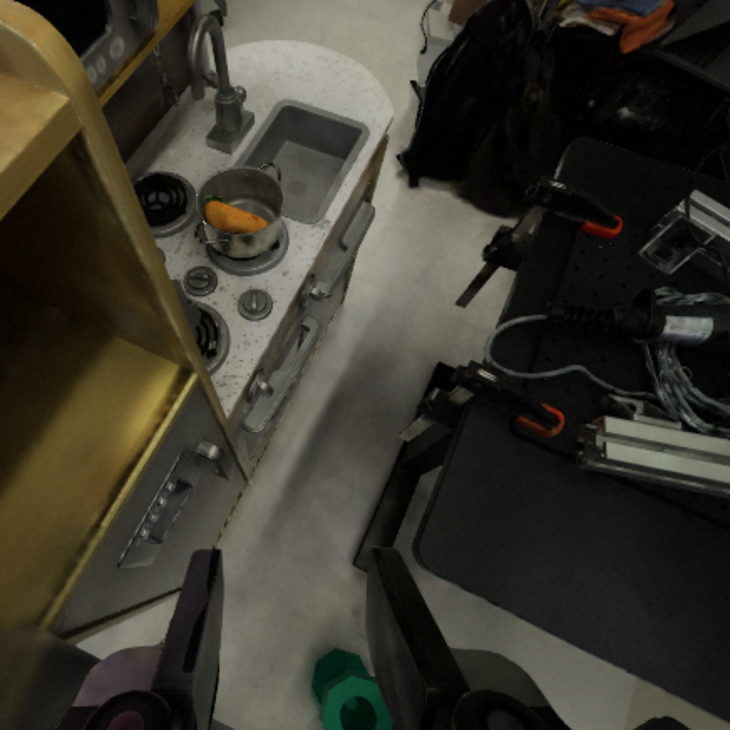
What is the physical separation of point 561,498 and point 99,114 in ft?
1.514

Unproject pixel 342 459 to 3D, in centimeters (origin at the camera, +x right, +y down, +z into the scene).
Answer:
(-9.4, 26.2, 111.5)

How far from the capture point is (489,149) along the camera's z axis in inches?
55.20

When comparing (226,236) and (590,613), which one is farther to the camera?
(226,236)

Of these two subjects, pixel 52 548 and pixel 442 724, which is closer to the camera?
pixel 442 724

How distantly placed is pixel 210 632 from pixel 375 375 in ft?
3.844

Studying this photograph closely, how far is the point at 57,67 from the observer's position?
0.132 meters

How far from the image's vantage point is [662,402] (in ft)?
1.578

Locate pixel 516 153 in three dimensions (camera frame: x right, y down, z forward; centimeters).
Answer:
(37.3, -59.0, 138.8)

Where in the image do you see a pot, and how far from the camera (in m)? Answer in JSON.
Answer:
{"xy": [236, 186], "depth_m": 0.641}

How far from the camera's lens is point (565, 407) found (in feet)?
1.540

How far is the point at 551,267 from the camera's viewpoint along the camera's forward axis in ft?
1.839

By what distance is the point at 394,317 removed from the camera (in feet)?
4.386

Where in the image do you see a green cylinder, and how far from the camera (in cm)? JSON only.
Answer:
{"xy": [350, 720], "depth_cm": 75.2}

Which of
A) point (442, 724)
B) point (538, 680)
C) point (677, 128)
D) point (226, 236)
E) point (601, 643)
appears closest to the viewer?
point (442, 724)

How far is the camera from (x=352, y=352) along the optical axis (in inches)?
49.49

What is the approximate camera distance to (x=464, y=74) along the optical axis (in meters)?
1.415

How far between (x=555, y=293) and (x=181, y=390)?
1.376ft

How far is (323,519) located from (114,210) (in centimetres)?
97.6
